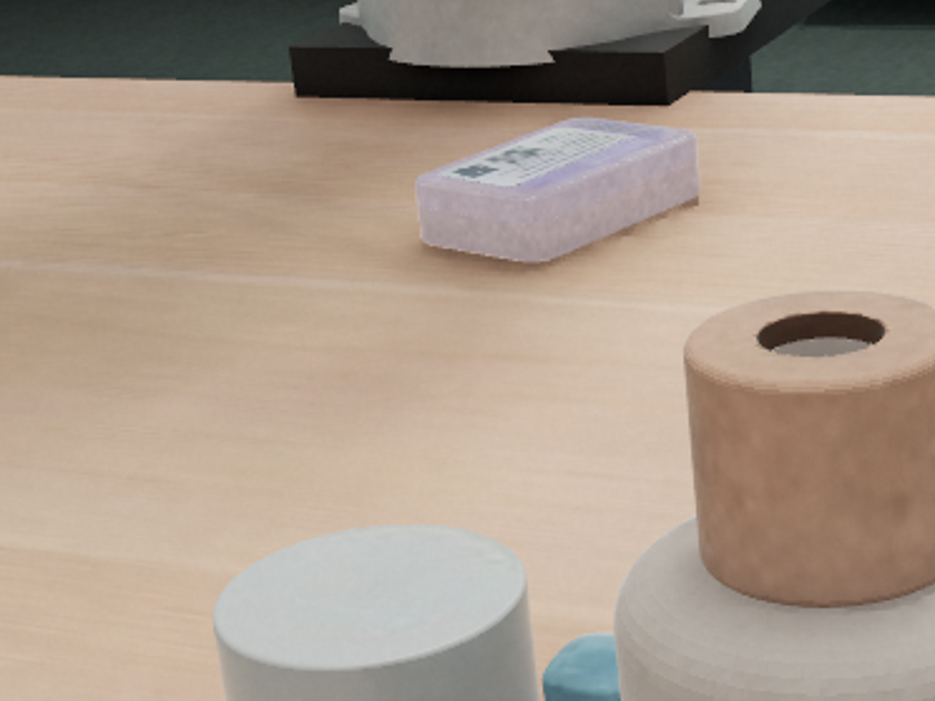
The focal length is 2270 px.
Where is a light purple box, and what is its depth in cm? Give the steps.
Position in the image: (561, 214)
Edges: (422, 240), (696, 137)
Size in the image = sqrt((696 - 422)^2 + (240 - 137)^2) = 293 px
True size: about 9.8 cm
Depth = focal length * true size / size in the image = 2270 * 9.8 / 293 = 75.9 cm
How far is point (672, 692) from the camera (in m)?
0.298
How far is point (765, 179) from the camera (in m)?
0.781
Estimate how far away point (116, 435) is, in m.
0.602
